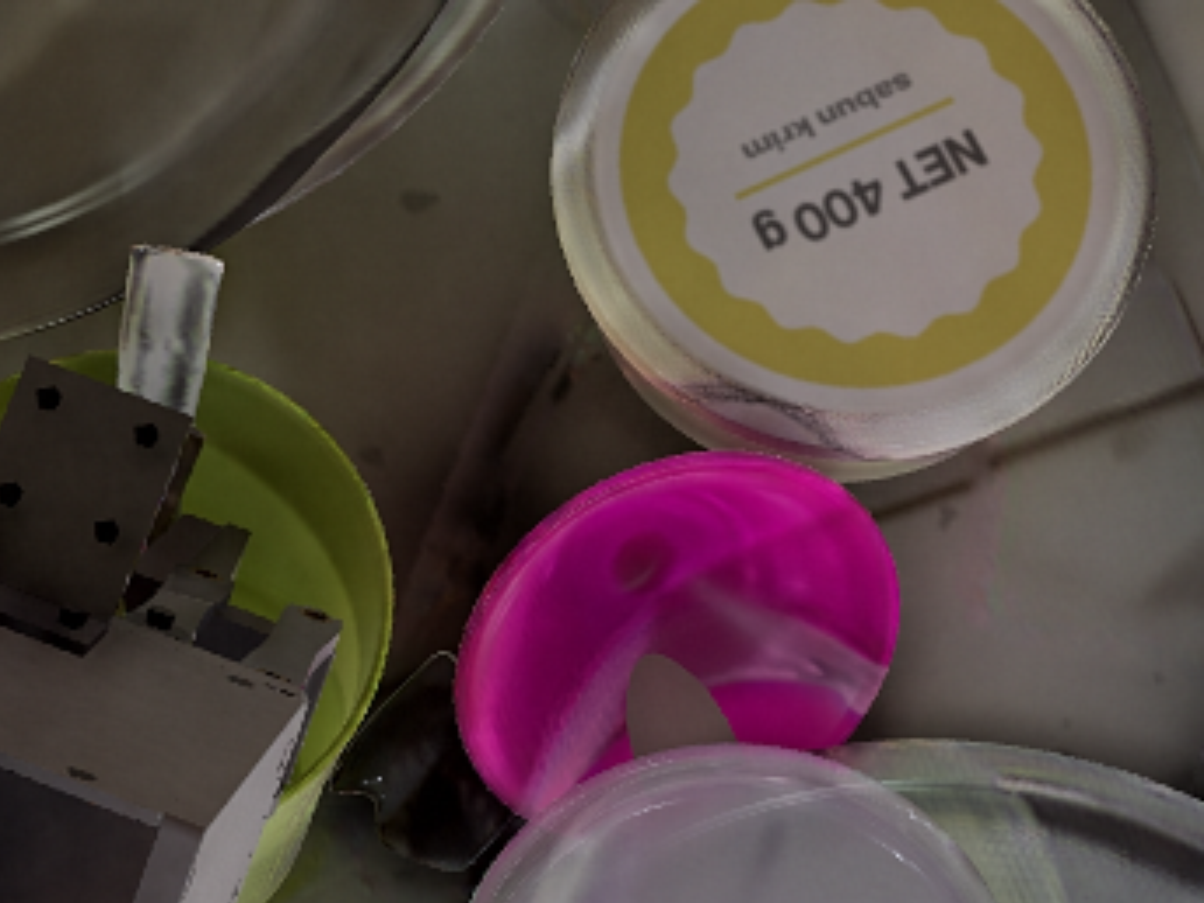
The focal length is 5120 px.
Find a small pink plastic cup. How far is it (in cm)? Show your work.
Location: (617, 589)
Opposite edges: (455, 671), (895, 568)
Size in pixels = √((895 − 455)² + (671 − 568)²) = 452 px
Real size ≈ 8.9 cm
Distance = focal length × real size / size in pixels = 5120 × 8.9 / 452 = 100.8 cm
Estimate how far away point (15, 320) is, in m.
0.91
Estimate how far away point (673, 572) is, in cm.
101.6
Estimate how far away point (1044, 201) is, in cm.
99.3
